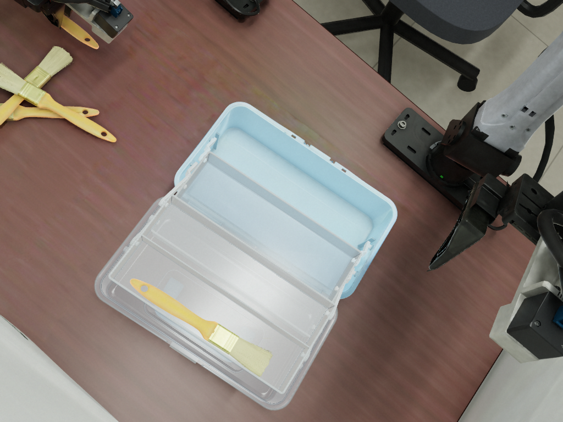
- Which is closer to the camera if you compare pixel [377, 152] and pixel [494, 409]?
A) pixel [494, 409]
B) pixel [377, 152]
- A)
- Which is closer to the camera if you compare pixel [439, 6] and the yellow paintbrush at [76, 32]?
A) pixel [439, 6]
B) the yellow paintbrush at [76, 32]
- B)
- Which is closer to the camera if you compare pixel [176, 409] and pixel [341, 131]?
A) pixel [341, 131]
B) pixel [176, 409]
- B)
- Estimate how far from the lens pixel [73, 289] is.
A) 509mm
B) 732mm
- B)
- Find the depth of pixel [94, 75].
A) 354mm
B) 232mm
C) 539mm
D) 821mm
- D)
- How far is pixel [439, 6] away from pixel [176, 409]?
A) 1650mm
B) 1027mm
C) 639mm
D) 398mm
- B)
